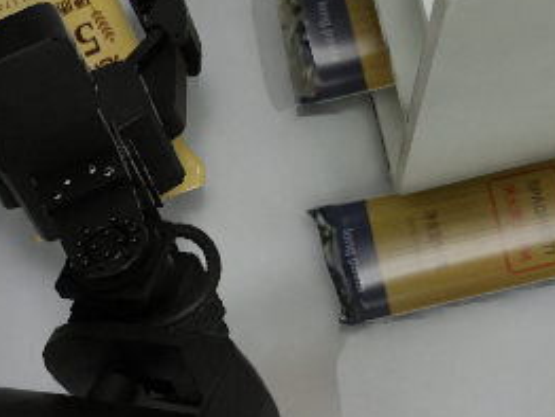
Along the camera's viewing axis, the spot at pixel 503,337 is 91 centimeters out.
Comparing the spot at pixel 198,79 with the spot at pixel 30,204, the nearer to the camera is the spot at pixel 30,204.
The spot at pixel 291,373 lies at roughly 92 centimeters from the camera.
The photo places the spot at pixel 452,318 at a depth of 92 centimeters.
The camera sees the spot at pixel 517,214 at a depth of 89 centimeters.
Going straight from the spot at pixel 452,318 to the spot at pixel 30,204 covers 27 centimeters.
The distance between the lens and the spot at pixel 9,151 is 76 centimeters.
The straight-line distance between the spot at pixel 517,214 and the spot at pixel 503,337 is 7 centimeters.
